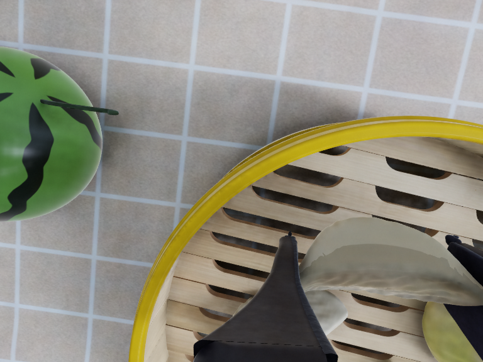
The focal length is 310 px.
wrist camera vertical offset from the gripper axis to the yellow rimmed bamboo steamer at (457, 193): Up by 0.5in
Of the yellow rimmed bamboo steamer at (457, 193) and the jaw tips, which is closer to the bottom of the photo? The jaw tips
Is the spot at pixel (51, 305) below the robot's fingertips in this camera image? Yes
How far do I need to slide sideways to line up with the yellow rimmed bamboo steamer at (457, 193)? Right by 2.0in
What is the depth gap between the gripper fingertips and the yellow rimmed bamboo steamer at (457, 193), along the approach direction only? 1.5in
